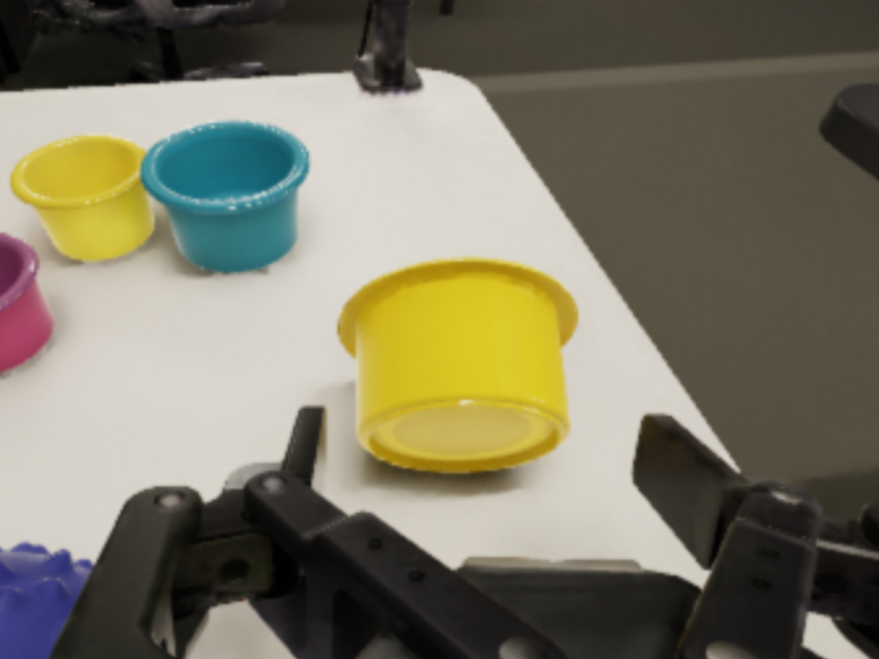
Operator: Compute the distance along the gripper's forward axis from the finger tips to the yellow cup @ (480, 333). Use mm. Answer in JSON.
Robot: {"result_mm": 9}
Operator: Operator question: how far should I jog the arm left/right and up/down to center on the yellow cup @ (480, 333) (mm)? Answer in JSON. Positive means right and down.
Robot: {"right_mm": 3, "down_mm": -24}
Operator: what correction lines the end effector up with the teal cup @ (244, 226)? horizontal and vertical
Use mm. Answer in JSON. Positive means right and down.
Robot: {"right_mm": -89, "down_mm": -43}
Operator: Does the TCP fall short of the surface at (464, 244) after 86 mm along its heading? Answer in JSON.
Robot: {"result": true}
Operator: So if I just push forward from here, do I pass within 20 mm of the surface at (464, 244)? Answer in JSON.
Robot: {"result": false}
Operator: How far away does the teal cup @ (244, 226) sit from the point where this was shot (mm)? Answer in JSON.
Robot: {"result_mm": 270}
